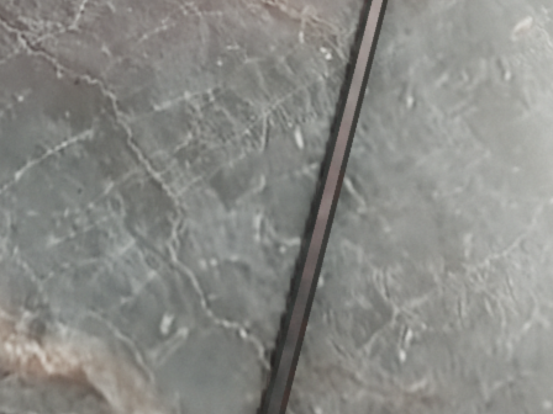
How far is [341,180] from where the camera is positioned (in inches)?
7.28

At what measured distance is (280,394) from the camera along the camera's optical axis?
0.562 feet

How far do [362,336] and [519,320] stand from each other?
0.126ft

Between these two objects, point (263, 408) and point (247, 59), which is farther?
point (247, 59)

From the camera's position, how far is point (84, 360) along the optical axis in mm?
180

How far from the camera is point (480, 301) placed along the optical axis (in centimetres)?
17.9

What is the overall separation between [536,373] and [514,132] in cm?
6.1

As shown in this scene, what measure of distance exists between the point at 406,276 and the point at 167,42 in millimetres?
87

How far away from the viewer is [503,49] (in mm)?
196

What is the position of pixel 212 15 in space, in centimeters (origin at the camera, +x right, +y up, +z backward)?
(-1.7, 5.1, -20.1)

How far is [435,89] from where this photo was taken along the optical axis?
194 millimetres

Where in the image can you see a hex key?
(301, 314)

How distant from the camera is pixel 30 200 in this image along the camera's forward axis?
19.0 centimetres

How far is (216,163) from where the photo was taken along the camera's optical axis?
19.1 cm

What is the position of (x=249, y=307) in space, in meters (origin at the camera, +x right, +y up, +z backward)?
(-0.006, -0.024, -0.181)

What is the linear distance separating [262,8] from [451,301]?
92 mm
